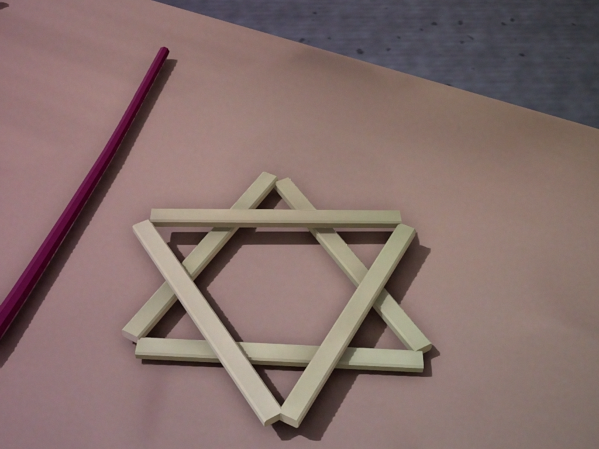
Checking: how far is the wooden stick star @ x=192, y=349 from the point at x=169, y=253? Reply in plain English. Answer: The estimated distance from the point at x=169, y=253 to the wooden stick star @ x=192, y=349 is 1.0 inches.
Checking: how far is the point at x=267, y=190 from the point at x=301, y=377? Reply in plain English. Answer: The estimated distance from the point at x=301, y=377 to the point at x=267, y=190 is 2.5 inches.
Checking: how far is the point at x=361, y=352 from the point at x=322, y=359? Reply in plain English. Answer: The estimated distance from the point at x=322, y=359 to the point at x=361, y=352 is 0.4 inches.
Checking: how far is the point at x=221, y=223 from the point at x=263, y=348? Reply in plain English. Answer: The estimated distance from the point at x=263, y=348 to the point at x=221, y=223 is 1.5 inches.
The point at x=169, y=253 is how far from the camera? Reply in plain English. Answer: From the lens, the point at x=169, y=253 is about 7.8 inches away.
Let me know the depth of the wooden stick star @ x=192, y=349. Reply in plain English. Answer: By my estimate, the wooden stick star @ x=192, y=349 is 7.2 inches from the camera.
